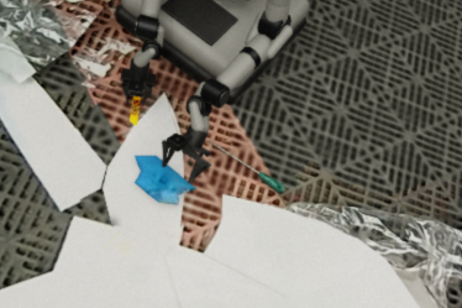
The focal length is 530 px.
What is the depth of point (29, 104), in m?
1.61
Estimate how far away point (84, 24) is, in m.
1.67
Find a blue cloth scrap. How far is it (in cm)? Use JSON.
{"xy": [166, 179], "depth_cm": 159.8}
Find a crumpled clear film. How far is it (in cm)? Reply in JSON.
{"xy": [432, 239], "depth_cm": 181.5}
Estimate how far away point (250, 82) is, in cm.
176.1
